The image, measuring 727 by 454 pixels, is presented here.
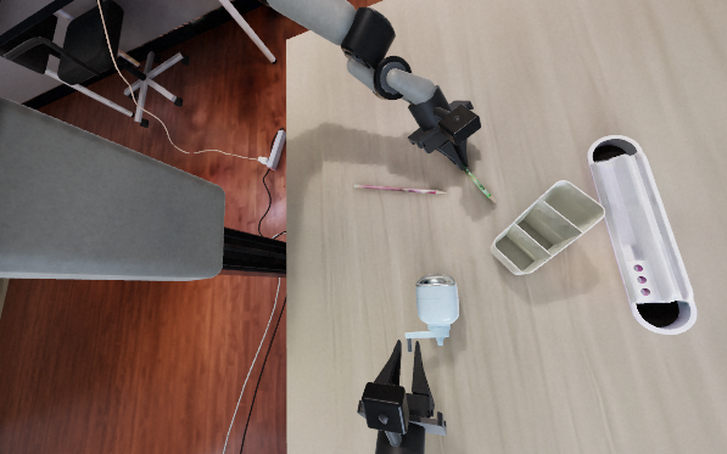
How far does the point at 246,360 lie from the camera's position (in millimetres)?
1449

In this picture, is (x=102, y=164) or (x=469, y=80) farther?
(x=469, y=80)

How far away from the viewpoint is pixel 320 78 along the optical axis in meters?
0.667

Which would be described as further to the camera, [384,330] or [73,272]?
[384,330]

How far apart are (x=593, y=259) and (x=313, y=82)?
668mm

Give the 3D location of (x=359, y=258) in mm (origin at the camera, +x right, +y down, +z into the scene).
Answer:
(-7, 62, 542)

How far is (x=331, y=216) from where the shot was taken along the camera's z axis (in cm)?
58.2

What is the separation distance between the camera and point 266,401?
4.487 feet

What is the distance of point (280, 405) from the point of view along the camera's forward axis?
133.7cm

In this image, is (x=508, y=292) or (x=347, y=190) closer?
(x=508, y=292)

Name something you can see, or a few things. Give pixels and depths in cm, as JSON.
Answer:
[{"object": "white pen holder", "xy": [540, 239], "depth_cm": 44.2}, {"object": "white power strip", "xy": [273, 164], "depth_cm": 159.4}, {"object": "light blue pencil sharpener", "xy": [435, 314], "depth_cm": 39.2}]

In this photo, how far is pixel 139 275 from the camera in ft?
1.208

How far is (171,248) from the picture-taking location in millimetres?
395

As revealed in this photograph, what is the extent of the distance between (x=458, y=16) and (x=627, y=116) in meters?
0.371

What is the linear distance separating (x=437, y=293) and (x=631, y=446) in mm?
316

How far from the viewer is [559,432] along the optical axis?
38.8 centimetres

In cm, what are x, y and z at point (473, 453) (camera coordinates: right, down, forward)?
(16.7, 34.4, 41.8)

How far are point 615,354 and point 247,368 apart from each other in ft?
4.999
